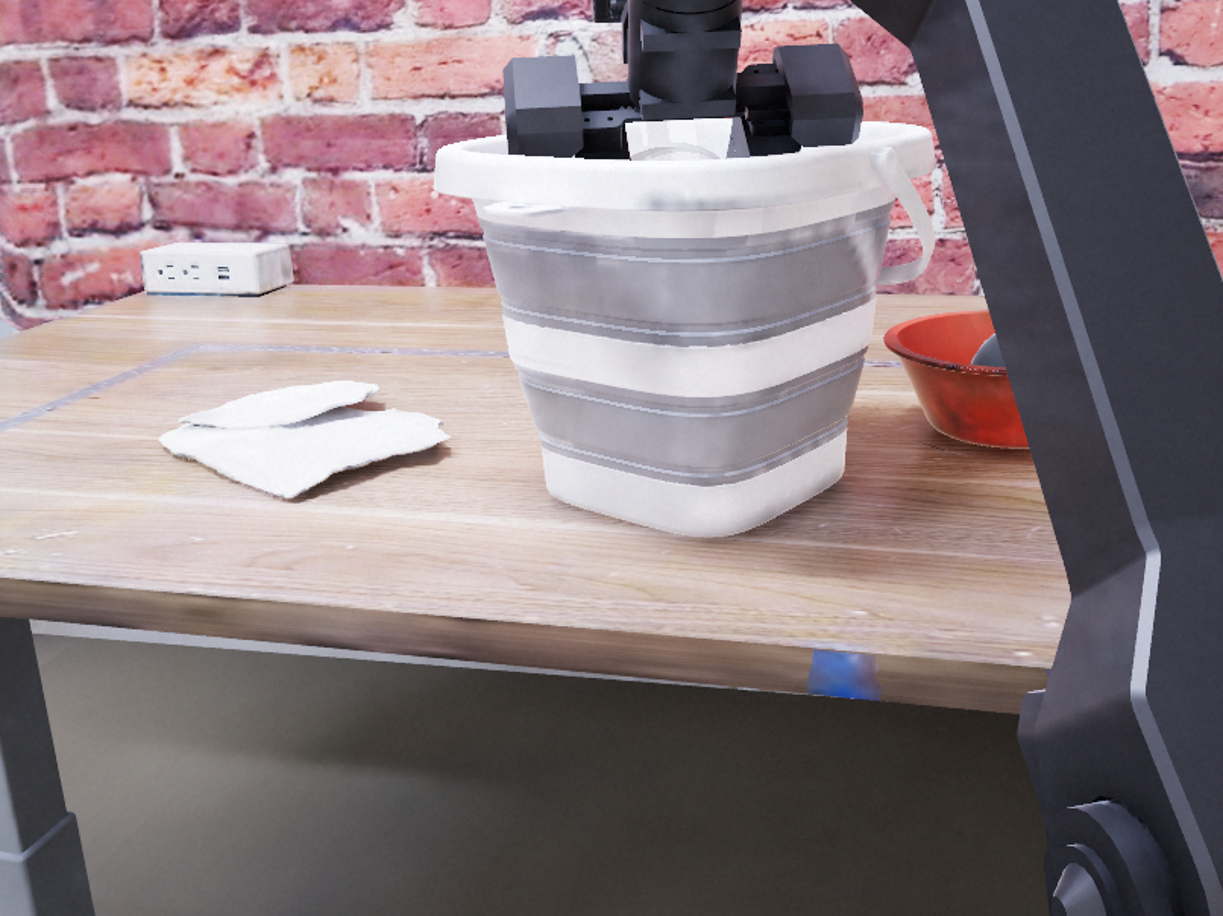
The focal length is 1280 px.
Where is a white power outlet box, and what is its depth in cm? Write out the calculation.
Location: (228, 278)
Edges: (141, 269), (292, 269)
Size in the image = 292 - 141 = 151 px
Actual size ~ 15.6 cm
Distance from the camera = focal length * actual size / size in the image = 1280 * 15.6 / 151 = 132.2 cm
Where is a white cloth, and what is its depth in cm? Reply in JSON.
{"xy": [267, 437], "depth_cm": 85.2}
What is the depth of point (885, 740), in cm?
207.9
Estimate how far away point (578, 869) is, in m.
1.791
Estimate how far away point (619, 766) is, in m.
2.035
